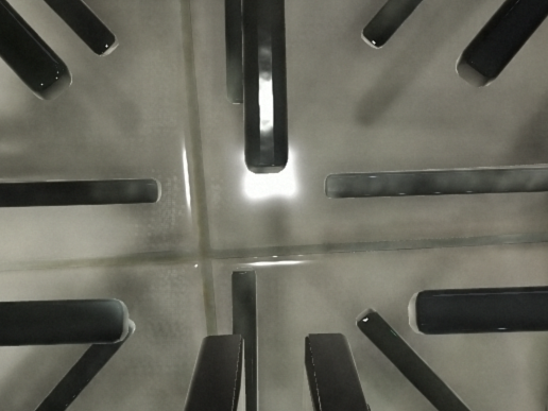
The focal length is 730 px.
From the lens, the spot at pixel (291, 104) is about 21.3 cm away.
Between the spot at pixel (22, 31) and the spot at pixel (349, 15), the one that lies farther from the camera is the spot at pixel (349, 15).
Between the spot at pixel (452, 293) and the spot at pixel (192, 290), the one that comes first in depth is the spot at pixel (452, 293).
